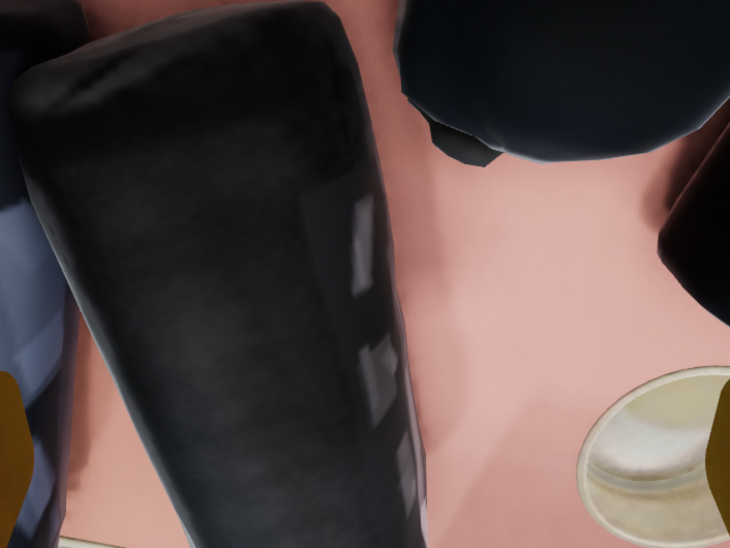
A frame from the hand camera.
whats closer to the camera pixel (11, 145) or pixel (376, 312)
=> pixel (11, 145)
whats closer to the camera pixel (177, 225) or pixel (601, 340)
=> pixel (177, 225)
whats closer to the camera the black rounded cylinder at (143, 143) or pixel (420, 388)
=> the black rounded cylinder at (143, 143)
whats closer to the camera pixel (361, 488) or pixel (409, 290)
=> pixel (361, 488)
